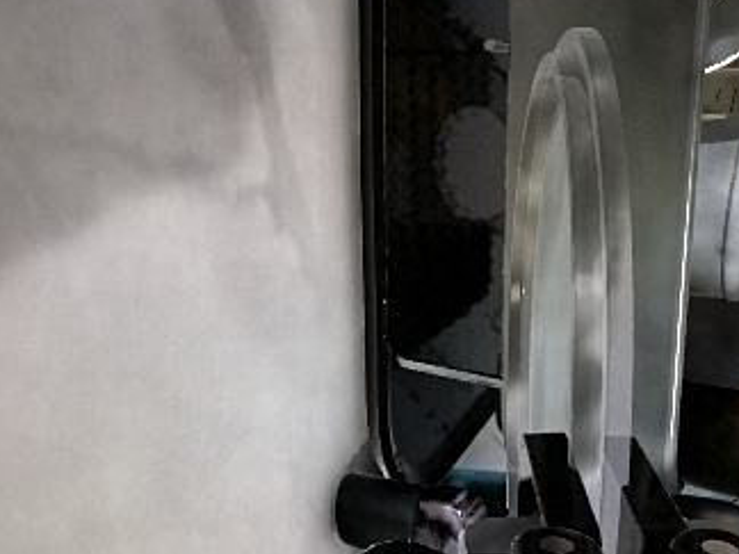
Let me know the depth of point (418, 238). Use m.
0.421
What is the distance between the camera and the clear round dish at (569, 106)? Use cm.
17.1
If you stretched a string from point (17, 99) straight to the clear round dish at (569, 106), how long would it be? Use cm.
12.6
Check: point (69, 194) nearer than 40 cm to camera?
yes
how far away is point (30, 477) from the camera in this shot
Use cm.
23.4
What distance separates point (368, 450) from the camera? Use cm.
41.2
